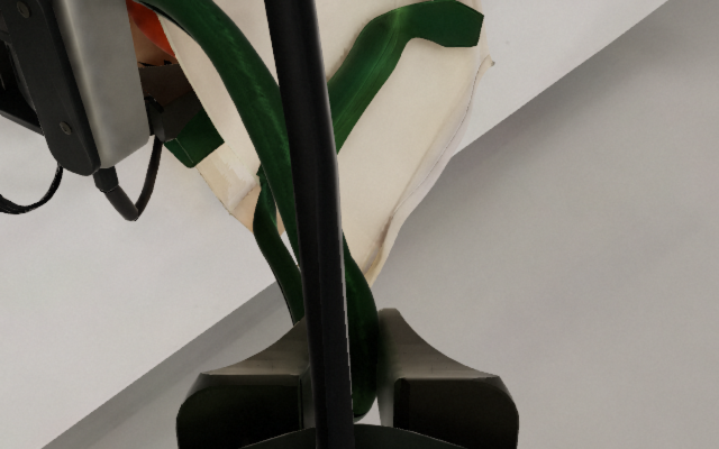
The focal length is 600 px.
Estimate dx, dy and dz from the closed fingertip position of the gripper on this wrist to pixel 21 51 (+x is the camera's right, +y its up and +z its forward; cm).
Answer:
(-12.1, 9.9, 2.9)

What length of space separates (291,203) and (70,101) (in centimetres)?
11.7

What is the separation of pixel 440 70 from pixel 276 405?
33.5 cm

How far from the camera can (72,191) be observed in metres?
0.422

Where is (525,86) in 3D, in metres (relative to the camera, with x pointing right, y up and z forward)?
(0.174, 0.144, 0.625)

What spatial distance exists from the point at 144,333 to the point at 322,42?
1.098 ft

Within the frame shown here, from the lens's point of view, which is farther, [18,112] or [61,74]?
[18,112]

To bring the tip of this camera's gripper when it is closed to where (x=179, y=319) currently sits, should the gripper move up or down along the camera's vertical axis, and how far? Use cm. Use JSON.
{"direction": "down", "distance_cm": 5.2}

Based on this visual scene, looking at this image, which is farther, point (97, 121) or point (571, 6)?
point (571, 6)

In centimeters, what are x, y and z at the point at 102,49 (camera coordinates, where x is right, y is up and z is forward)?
(-9.4, 6.4, 21.7)

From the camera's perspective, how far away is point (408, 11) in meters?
0.373

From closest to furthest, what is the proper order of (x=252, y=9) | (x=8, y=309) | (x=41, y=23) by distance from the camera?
(x=41, y=23) → (x=252, y=9) → (x=8, y=309)

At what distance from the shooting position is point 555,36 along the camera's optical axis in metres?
0.602

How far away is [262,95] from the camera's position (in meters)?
0.167

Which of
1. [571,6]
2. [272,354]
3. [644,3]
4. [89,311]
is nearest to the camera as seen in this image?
[272,354]

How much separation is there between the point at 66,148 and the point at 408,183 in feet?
0.717

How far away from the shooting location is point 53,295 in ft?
1.527

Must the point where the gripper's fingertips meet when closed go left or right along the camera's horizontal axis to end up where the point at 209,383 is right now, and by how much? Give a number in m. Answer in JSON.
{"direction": "left", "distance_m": 0.027}

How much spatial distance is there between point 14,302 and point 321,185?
45.8 cm

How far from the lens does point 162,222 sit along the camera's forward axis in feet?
1.574

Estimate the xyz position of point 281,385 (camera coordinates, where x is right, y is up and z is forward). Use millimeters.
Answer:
(-15, -30, 112)

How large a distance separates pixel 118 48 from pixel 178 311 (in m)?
0.365

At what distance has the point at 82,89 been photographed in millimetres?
221

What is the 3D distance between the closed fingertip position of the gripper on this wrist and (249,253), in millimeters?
379

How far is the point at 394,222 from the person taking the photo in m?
0.395

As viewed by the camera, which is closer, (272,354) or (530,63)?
(272,354)

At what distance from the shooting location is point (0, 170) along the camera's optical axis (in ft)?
1.267
